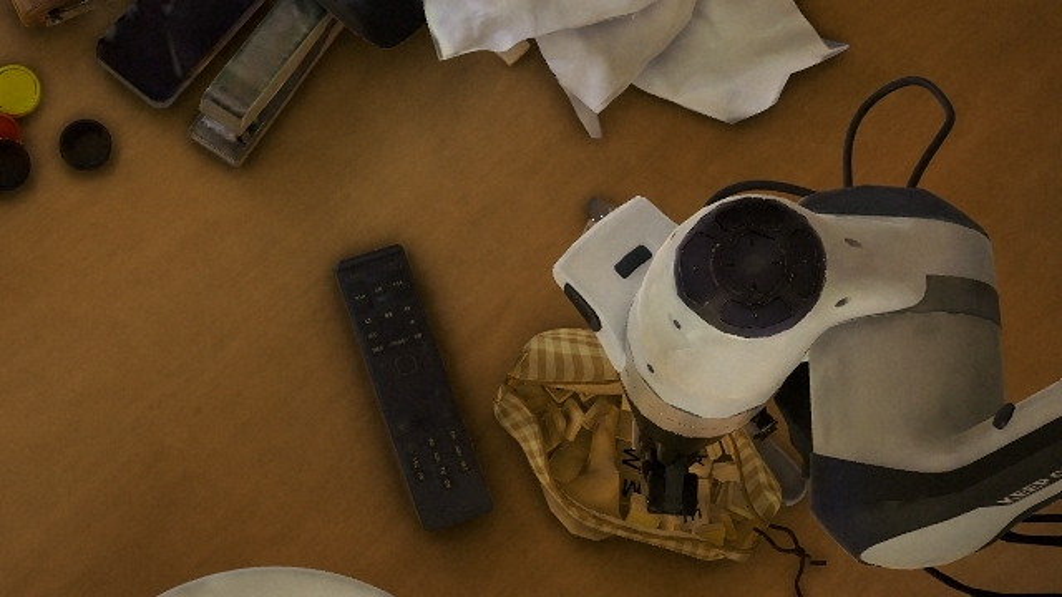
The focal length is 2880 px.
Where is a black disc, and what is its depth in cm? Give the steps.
Position in the image: (92, 143)
Opposite edges: (59, 145), (112, 145)
Size in pixels = 112 - 59 = 53 px
Actual size ~ 3.2 cm
Distance from the camera = focal length * actual size / size in pixels = 2880 * 3.2 / 53 = 173.9 cm
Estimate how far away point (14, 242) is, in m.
1.741
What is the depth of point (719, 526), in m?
1.700
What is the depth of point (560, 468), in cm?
172.5
